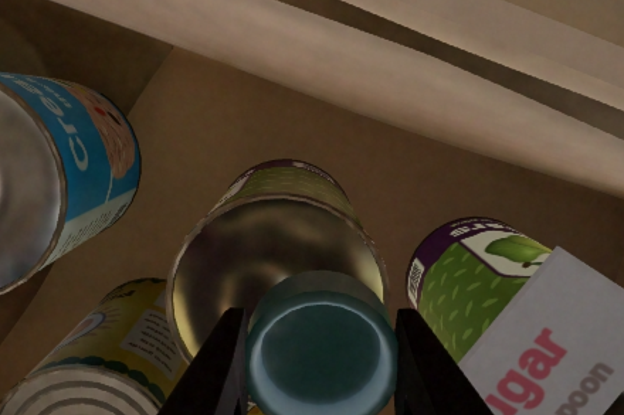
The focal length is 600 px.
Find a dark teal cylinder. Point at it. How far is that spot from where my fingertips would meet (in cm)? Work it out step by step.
Where the fingertips would meet: pixel (321, 330), depth: about 10.8 cm
Dark teal cylinder: pixel (341, 370), depth: about 11.2 cm
Forward = object depth - fingertip depth = 11.2 - 10.8 = 0.4 cm
Right of the fingertips: about 0.4 cm
Down from the fingertips: about 0.8 cm
Distance = sqrt(forward^2 + right^2 + down^2) = sqrt(0.4^2 + 0.4^2 + 0.8^2) = 1.0 cm
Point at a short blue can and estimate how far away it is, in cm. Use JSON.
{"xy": [7, 162], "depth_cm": 16.1}
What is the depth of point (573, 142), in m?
0.08
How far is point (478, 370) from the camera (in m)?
0.15
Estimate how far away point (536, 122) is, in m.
0.08
